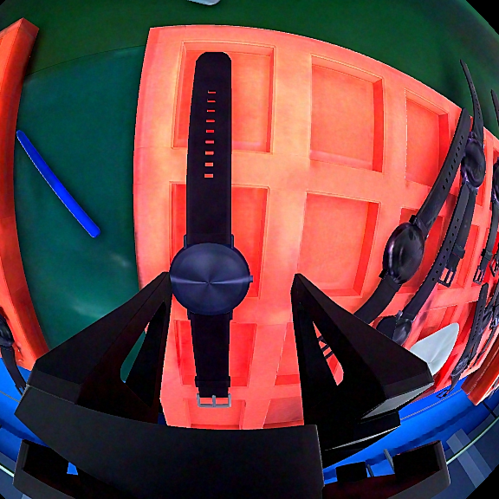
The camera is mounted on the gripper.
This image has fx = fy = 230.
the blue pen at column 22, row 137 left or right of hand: left
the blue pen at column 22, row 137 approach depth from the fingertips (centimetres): 6.5
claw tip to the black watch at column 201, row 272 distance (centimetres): 1.8
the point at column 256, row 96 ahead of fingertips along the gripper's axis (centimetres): 6.2
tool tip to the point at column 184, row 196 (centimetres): 5.6
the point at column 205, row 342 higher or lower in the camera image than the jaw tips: lower
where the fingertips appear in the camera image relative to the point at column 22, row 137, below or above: below
